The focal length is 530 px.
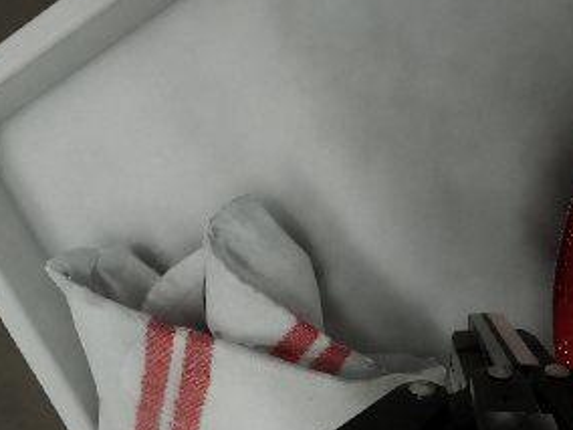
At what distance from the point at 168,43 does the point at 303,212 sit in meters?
0.089

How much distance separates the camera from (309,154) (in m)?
0.214

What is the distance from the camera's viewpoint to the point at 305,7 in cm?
20.3

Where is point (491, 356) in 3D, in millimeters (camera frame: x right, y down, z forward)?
(51, 35, 127)

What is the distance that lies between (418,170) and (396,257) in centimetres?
3.6

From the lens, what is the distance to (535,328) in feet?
0.653

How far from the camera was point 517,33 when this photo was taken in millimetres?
182

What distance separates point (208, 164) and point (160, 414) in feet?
0.323

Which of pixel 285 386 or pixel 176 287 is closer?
pixel 285 386

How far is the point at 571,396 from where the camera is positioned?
0.104m

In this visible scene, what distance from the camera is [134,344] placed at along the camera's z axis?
0.200m

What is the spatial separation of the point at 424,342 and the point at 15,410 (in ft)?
4.350

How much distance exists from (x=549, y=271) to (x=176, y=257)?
0.510 feet

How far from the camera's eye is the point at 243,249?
0.632 feet

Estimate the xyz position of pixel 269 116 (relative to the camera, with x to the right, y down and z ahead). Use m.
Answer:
(-0.006, -0.040, 0.216)

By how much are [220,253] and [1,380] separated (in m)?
1.310

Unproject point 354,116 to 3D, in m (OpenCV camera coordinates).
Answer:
(0.027, -0.039, 0.205)

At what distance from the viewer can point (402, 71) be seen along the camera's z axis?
0.196 m

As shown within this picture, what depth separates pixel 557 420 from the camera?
0.099 meters
